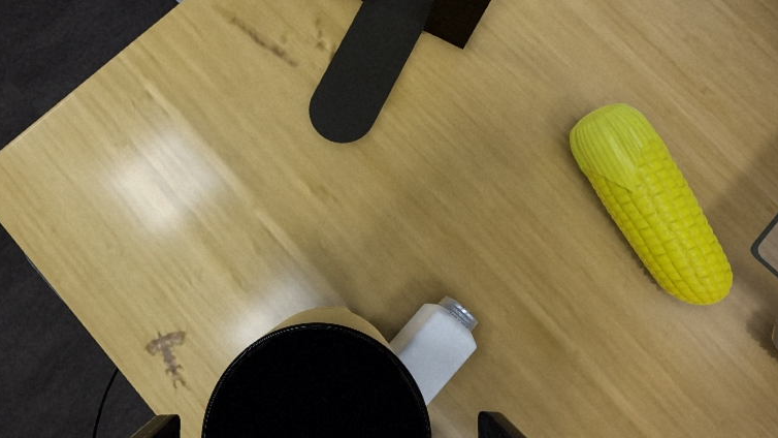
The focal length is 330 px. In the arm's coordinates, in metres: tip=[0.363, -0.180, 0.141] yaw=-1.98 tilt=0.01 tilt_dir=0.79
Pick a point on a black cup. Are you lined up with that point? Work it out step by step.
Black cup: at (310, 380)
Going straight down, the gripper lands at: (337, 335)
Gap right in the picture ~ -0.018 m
Gap up in the picture ~ -0.026 m
Picture right, in the arm's axes = (cos(yaw), sin(yaw)) = (cos(-1.98), sin(-1.98)) = (-0.398, -0.917)
Picture up, in the arm's axes = (-sin(yaw), cos(yaw)) = (0.917, -0.398)
Move = gap right * picture right + gap up * picture up = -0.018 * (-0.398, -0.917) + (-0.026) * (0.917, -0.398) = (-0.017, 0.027) m
Target = tip + move = (0.363, -0.180) + (-0.017, 0.027) = (0.346, -0.153) m
Distance to move = sqrt((-0.017)**2 + 0.027**2) = 0.032 m
Lined up (within 0.02 m)? 0.032 >= 0.02, so no
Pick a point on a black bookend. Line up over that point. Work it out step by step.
Black bookend: at (454, 8)
Going straight down, the gripper lands at: (337, 335)
Gap right in the picture ~ 0.078 m
Gap up in the picture ~ 0.220 m
Picture right, in the arm's axes = (cos(yaw), sin(yaw)) = (cos(-1.98), sin(-1.98)) = (-0.398, -0.917)
Picture up, in the arm's axes = (-sin(yaw), cos(yaw)) = (0.917, -0.398)
Move = gap right * picture right + gap up * picture up = 0.078 * (-0.398, -0.917) + 0.220 * (0.917, -0.398) = (0.171, -0.159) m
Target = tip + move = (0.363, -0.180) + (0.171, -0.159) = (0.534, -0.339) m
Distance to move = sqrt(0.171**2 + (-0.159)**2) = 0.233 m
Lined up already (within 0.02 m)? 0.233 >= 0.02, so no
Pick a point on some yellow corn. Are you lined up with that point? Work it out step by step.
Yellow corn: at (663, 225)
Going straight down, the gripper lands at: (337, 335)
Gap right in the picture ~ 0.203 m
Gap up in the picture ~ 0.075 m
Picture right, in the arm's axes = (cos(yaw), sin(yaw)) = (cos(-1.98), sin(-1.98)) = (-0.398, -0.917)
Picture up, in the arm's axes = (-sin(yaw), cos(yaw)) = (0.917, -0.398)
Move = gap right * picture right + gap up * picture up = 0.203 * (-0.398, -0.917) + 0.075 * (0.917, -0.398) = (-0.012, -0.216) m
Target = tip + move = (0.363, -0.180) + (-0.012, -0.216) = (0.351, -0.396) m
Distance to move = sqrt((-0.012)**2 + (-0.216)**2) = 0.216 m
Lined up (within 0.02 m)? 0.216 >= 0.02, so no
